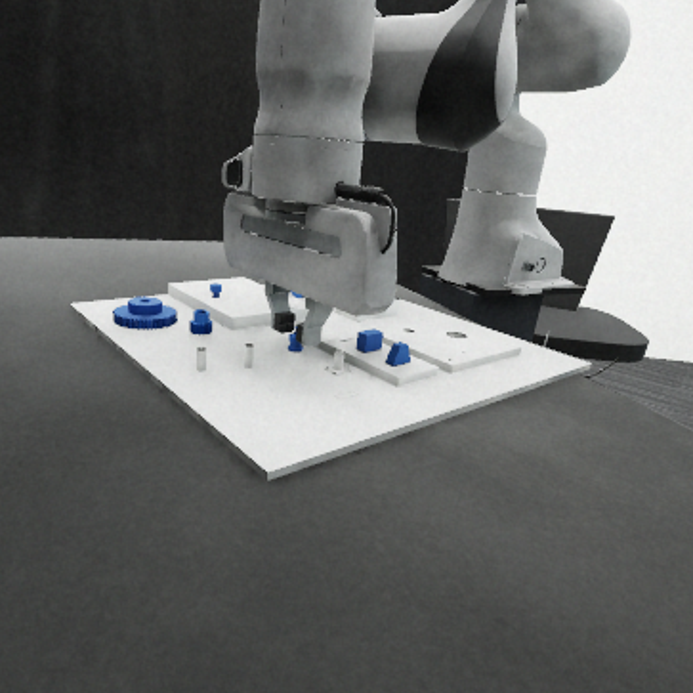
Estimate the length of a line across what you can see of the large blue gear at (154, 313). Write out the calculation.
Physical size ≈ 6.2 cm
Edges: (113, 313), (177, 313)
Size in the image = 177 - 113 = 64 px
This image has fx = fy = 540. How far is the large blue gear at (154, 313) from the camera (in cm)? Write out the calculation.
Depth = focal length · physical size / size in the image = 540 · 6.2 / 64 = 52.3 cm
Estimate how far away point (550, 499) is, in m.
0.318
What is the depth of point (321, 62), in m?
0.376
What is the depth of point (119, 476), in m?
0.306
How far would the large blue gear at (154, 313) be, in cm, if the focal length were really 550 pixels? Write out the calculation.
Depth = focal length · physical size / size in the image = 550 · 6.2 / 64 = 53.3 cm
